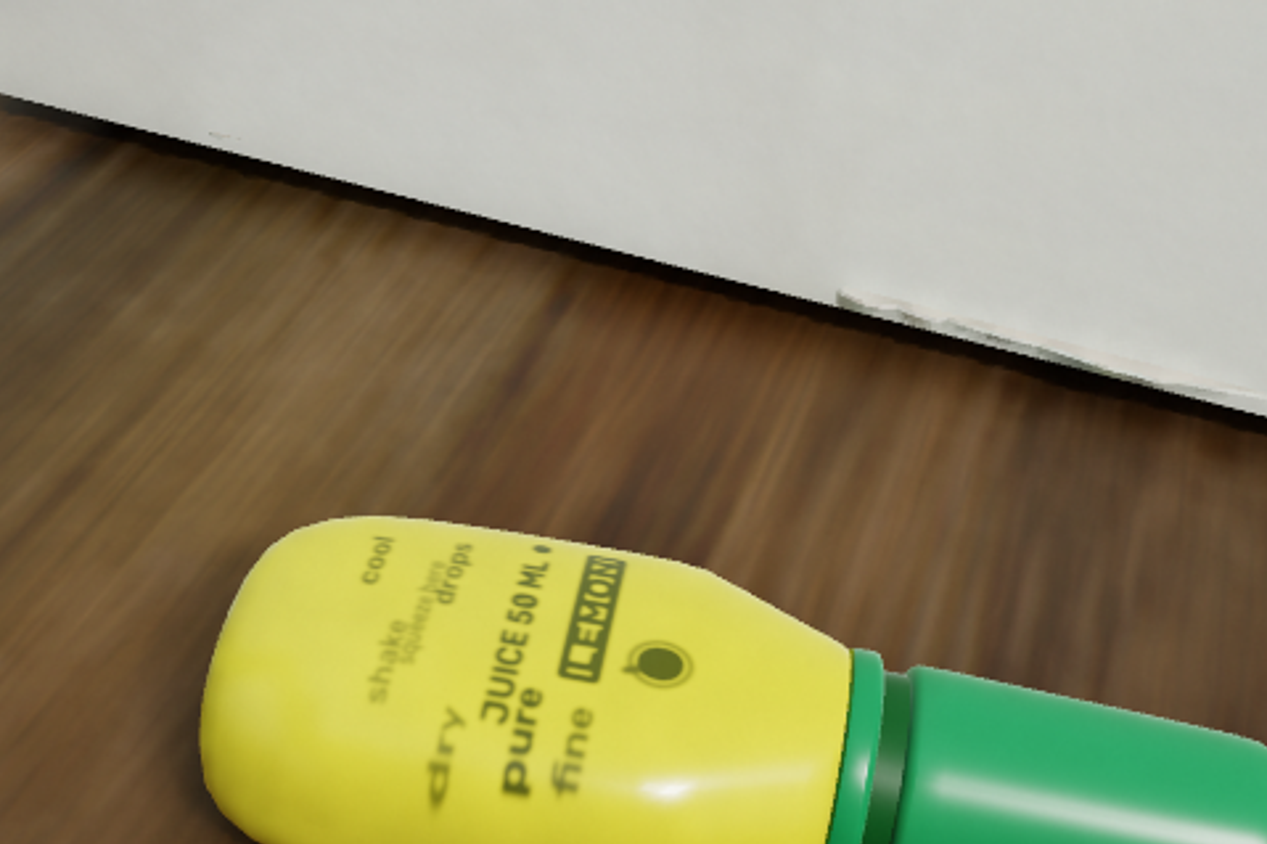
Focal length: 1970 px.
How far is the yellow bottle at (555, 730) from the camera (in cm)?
17.1
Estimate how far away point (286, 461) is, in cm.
23.5
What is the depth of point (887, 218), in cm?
25.9
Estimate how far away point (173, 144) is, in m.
0.29
